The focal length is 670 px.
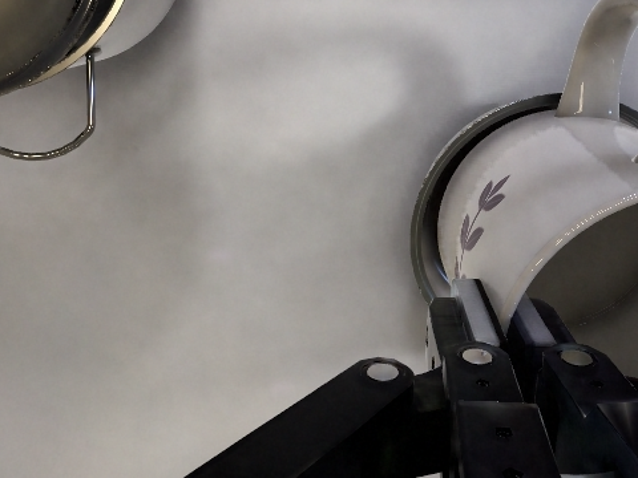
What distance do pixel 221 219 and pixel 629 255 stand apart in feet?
0.49

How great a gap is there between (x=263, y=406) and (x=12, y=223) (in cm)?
12.3

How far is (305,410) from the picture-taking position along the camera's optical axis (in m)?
0.11

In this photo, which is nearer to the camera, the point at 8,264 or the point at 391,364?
the point at 391,364

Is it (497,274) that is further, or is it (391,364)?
(497,274)

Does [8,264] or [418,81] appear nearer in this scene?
[418,81]

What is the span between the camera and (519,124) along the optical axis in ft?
0.70

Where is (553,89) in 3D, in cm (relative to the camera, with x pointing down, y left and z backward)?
(-5.4, -8.5, -23.8)

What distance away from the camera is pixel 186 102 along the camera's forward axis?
0.803 ft

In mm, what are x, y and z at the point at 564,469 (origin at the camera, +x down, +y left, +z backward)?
(39, -42, -113)

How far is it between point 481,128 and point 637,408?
0.13 meters

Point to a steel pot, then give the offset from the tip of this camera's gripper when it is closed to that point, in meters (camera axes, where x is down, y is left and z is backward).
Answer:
(113, 17), offset (-0.074, 0.091, -0.002)

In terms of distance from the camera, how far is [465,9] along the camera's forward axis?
23.0cm

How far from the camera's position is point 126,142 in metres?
0.25

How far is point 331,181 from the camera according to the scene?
253 mm

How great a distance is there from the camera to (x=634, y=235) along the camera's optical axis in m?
0.23

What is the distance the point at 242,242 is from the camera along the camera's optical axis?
262 millimetres

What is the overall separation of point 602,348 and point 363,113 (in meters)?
0.12
